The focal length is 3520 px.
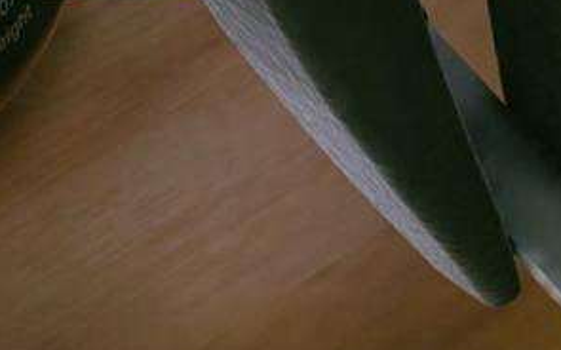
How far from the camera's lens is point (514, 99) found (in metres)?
0.431

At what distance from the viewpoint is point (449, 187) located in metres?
0.404

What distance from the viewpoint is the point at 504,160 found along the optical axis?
427 millimetres

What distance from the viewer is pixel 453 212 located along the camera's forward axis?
0.407 m

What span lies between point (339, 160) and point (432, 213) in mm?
15

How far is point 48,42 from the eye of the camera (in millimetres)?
708

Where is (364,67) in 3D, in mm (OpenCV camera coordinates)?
(9, -12, 384)

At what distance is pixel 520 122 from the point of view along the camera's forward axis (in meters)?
0.431

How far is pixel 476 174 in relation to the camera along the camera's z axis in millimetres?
406

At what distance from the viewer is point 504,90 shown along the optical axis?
431mm

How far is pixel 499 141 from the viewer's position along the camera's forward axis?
428 mm

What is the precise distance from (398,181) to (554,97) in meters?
0.033

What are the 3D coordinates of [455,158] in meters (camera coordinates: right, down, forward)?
(0.020, -0.002, 0.402)

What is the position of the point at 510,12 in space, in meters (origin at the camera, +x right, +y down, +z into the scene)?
(0.027, -0.019, 0.420)
